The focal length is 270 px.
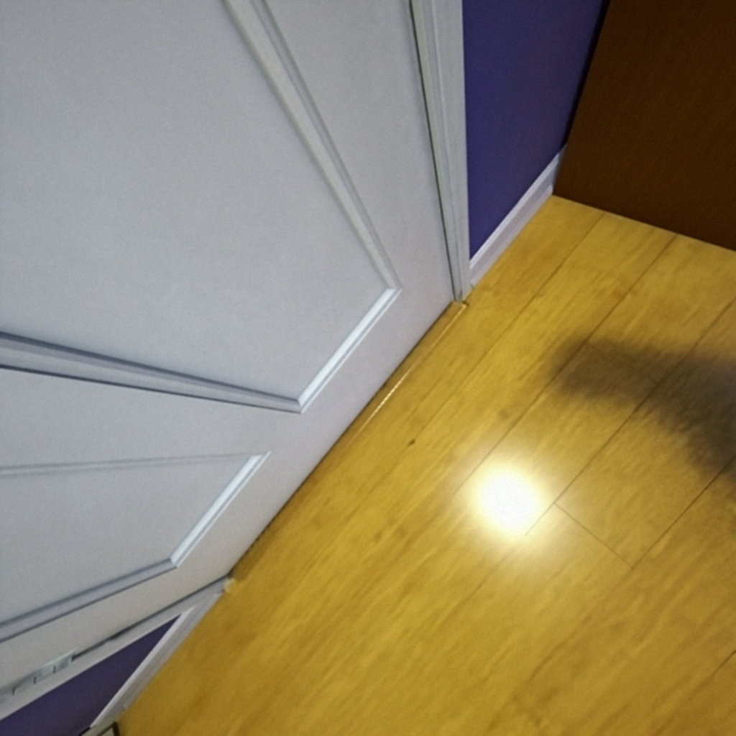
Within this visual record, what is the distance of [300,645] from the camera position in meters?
0.622

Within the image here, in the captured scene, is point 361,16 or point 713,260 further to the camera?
point 713,260

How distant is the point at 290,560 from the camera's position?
67.8 cm

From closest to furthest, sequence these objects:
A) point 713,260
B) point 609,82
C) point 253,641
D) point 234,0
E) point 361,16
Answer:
point 234,0 < point 361,16 < point 609,82 < point 713,260 < point 253,641

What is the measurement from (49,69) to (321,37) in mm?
165

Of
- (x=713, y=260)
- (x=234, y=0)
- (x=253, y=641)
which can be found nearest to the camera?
(x=234, y=0)

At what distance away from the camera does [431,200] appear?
38.8 cm

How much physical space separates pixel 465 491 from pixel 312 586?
43.5 centimetres

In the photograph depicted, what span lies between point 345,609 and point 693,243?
106.1cm

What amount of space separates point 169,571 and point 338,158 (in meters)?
0.712

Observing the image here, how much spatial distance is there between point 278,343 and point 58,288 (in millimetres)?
202

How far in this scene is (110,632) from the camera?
480 mm

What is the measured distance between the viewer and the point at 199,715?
669mm

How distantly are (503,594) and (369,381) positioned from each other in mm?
486

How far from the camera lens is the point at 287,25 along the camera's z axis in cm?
17.8

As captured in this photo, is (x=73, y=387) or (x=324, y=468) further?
(x=324, y=468)

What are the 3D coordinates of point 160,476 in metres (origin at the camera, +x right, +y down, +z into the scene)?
(-0.277, 0.144, 0.358)

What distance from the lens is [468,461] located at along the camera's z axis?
58.7 cm

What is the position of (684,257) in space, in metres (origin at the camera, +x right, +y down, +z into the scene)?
(0.631, -0.220, 0.535)

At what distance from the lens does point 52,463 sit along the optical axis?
9.59 inches

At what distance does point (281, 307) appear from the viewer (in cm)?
33.2

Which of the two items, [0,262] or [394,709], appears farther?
[394,709]

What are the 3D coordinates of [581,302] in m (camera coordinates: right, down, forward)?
(0.463, -0.143, 0.583)
